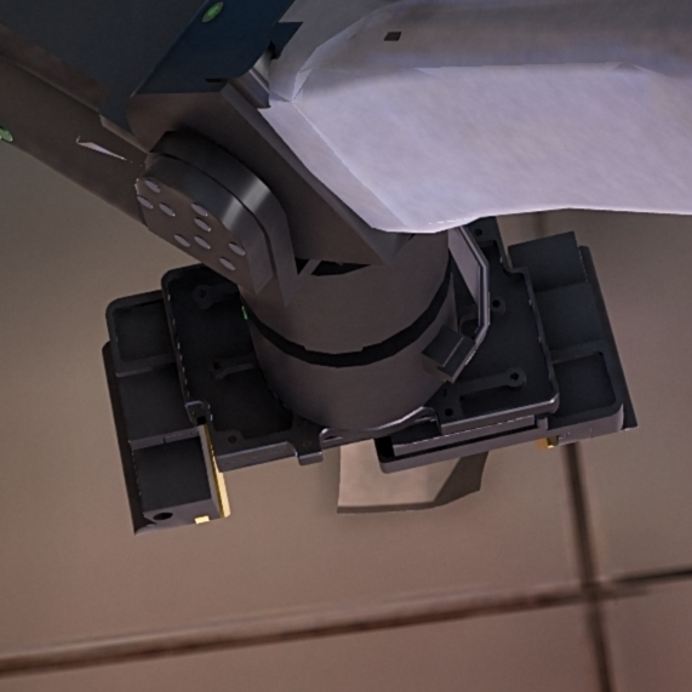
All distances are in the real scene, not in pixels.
Euclidean distance the spot at pixel (625, 169) to the spot at pixel (576, 411)	11 inches
the spot at pixel (364, 198) distance from viewpoint	24 inches
closer to viewer the spot at pixel (625, 169) vs the spot at pixel (129, 381)	the spot at pixel (625, 169)
